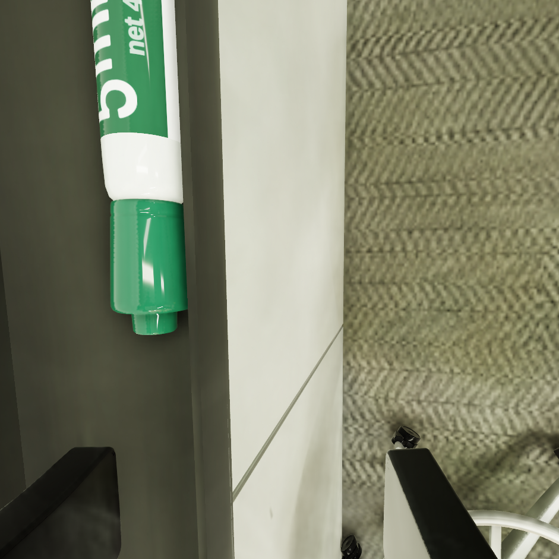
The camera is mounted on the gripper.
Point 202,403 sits 3.3 inches from the camera.
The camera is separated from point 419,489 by 1.9 inches.
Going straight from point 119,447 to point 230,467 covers 1.3 inches.
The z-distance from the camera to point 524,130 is 32.4 inches.
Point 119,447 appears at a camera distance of 4.3 inches.
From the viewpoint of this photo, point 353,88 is 36.7 inches away.
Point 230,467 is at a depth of 3.9 inches.
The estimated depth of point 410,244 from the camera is 36.0 inches.
